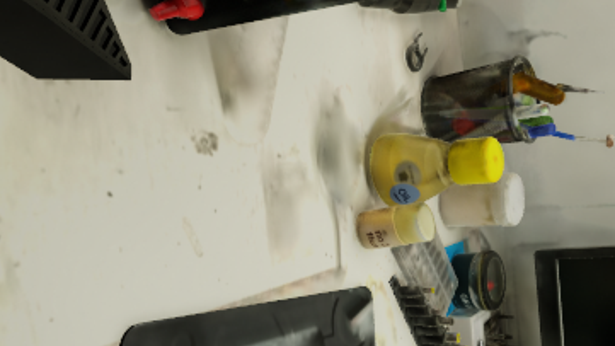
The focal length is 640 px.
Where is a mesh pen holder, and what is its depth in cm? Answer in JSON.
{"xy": [481, 91], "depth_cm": 64.3}
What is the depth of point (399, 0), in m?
0.602
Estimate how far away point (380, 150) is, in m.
0.587
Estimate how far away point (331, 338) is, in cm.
53.4
